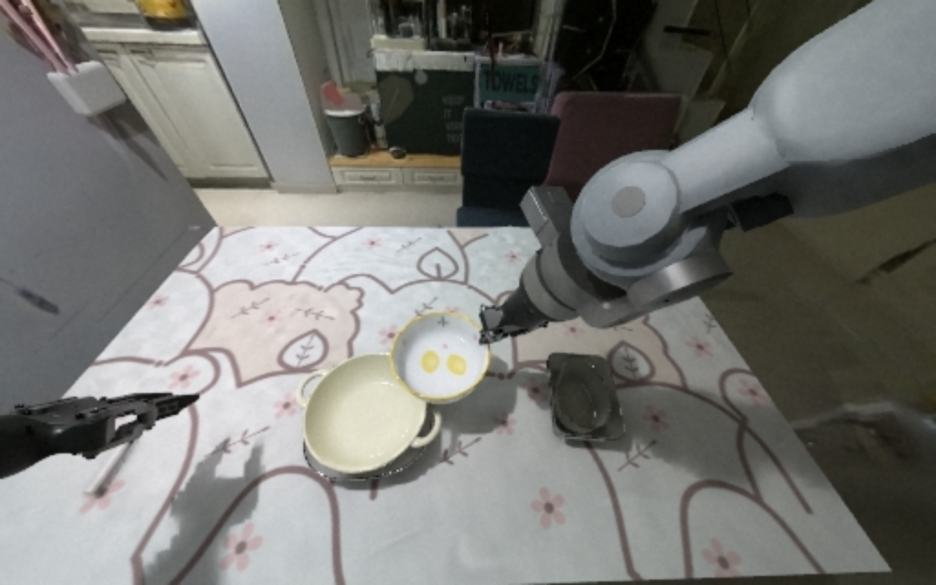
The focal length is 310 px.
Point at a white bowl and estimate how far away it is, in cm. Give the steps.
Location: (443, 351)
Edge pixels: (409, 392), (471, 320)
Size in pixels = sqrt((471 - 409)**2 + (392 - 320)**2) = 95 px
Actual size ~ 14.0 cm
Distance = focal length * actual size / size in pixels = 310 * 14.0 / 95 = 45.7 cm
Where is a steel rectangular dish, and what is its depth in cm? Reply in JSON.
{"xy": [613, 432], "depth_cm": 46.1}
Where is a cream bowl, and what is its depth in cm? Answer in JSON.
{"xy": [339, 417], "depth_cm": 47.6}
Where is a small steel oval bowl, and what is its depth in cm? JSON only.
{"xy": [578, 386], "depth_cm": 52.6}
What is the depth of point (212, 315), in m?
0.62
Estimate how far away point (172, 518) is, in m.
0.40
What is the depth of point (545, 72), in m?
1.75
